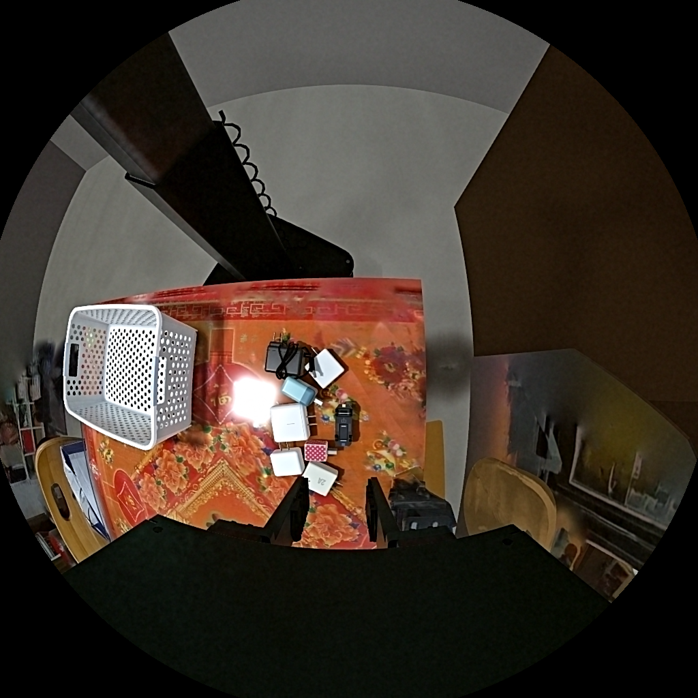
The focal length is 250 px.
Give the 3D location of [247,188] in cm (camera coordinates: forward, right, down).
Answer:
(36.9, -18.5, -29.3)

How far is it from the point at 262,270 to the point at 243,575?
0.651m

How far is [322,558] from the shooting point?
0.206 ft

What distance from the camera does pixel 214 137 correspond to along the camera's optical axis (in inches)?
9.00

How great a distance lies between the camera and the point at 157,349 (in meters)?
0.275

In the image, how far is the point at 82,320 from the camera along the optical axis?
309 millimetres

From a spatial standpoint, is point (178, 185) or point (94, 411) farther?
point (94, 411)

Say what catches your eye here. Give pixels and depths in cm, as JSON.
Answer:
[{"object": "black charger", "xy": [271, 365], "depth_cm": 36.8}, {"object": "large white charger", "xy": [282, 416], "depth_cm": 36.3}, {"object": "toy car", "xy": [340, 415], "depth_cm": 36.9}, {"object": "light blue charger", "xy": [290, 386], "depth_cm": 35.5}, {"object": "white perforated plastic basket", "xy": [148, 320], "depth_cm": 34.6}]

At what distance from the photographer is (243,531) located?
7.7 cm

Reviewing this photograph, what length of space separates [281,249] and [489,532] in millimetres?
702

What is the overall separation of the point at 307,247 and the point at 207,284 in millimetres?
397

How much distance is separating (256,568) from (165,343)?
352 mm

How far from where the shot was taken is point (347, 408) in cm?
37.0

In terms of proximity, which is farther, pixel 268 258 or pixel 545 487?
pixel 268 258

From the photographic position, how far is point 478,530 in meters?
0.478

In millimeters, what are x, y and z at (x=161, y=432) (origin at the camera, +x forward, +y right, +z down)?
(288, -278, 124)

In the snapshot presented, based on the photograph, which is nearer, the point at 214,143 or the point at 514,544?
the point at 514,544

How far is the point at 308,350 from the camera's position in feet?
1.263
